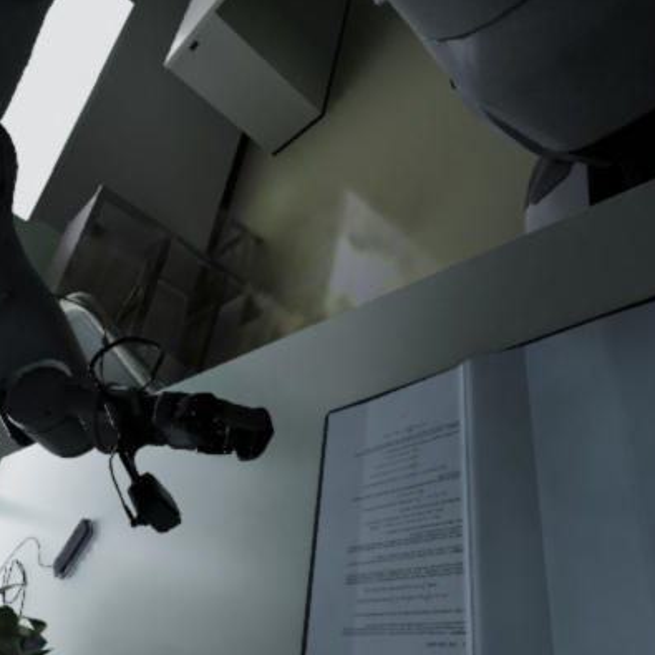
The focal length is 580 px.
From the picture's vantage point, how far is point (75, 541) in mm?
1017

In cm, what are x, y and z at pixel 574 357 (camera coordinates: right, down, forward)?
(20.6, 2.8, 50.9)

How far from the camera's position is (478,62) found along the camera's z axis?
56.0cm

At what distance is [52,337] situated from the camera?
614 mm

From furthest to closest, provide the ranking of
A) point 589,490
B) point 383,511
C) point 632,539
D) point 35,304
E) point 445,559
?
point 35,304
point 383,511
point 445,559
point 589,490
point 632,539

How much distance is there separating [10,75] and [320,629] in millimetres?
633

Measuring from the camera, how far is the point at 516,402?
523 millimetres

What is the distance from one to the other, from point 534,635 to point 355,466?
25.2 cm

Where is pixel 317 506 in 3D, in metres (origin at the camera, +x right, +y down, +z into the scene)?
(-0.012, 0.204, 0.638)

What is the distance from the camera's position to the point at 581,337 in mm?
515

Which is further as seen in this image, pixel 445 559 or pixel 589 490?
pixel 445 559

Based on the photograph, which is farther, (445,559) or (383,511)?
(383,511)

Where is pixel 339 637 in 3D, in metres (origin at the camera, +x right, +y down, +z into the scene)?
(0.011, 0.293, 0.521)

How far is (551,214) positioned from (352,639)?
0.89 metres

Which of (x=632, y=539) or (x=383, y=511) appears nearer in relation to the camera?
(x=632, y=539)

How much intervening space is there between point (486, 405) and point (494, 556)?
137mm

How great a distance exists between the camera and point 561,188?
1.16 metres

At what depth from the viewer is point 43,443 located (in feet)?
2.02

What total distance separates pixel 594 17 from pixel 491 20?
78 millimetres

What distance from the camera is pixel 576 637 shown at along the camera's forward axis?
393 millimetres

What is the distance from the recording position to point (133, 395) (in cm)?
59.9

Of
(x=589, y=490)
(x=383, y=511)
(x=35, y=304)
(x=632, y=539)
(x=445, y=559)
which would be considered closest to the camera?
(x=632, y=539)

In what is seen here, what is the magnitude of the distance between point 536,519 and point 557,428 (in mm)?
77
